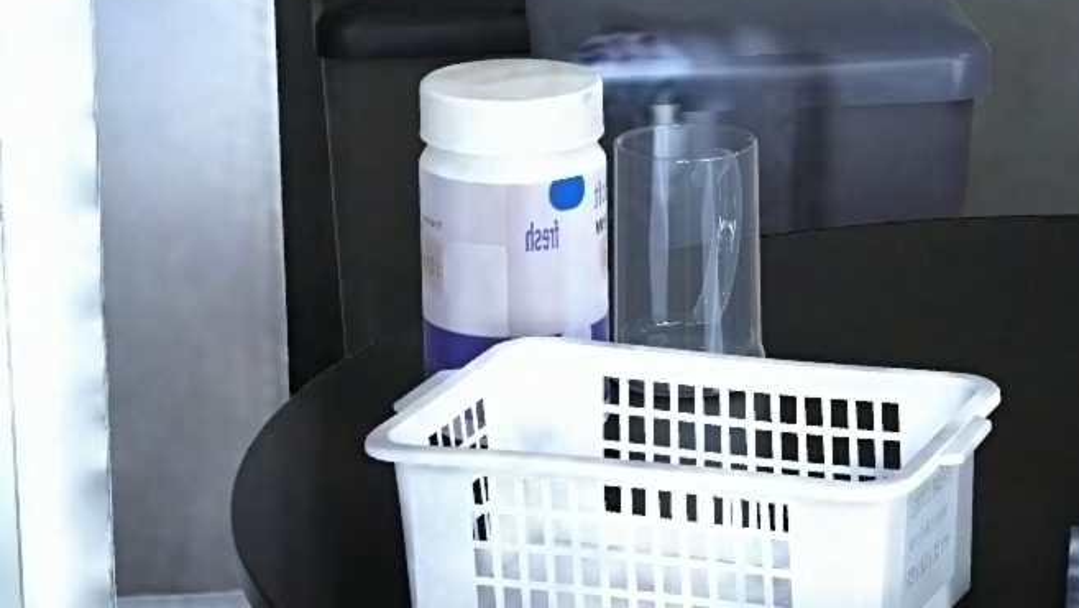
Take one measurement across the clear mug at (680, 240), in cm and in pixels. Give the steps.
Physical size ~ 8.7 cm
Edge pixels: (614, 240), (758, 240)
Size in pixels = 758 - 614 = 144 px
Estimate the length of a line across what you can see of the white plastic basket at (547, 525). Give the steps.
Physical size ~ 29.6 cm
Edge pixels: (396, 472), (973, 472)
Size in pixels = 973 - 396 = 577 px
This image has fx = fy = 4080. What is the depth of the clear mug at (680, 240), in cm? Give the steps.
Depth = focal length * physical size / size in pixels = 4080 * 8.7 / 144 = 246.5 cm
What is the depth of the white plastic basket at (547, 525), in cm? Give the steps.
Depth = focal length * physical size / size in pixels = 4080 * 29.6 / 577 = 209.3 cm
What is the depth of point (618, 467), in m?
2.002
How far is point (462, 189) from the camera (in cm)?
233.8
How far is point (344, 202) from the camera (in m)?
4.168
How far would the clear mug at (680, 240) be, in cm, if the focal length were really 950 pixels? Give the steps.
Depth = focal length * physical size / size in pixels = 950 * 8.7 / 144 = 57.4 cm
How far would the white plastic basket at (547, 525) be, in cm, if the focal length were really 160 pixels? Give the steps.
Depth = focal length * physical size / size in pixels = 160 * 29.6 / 577 = 8.2 cm
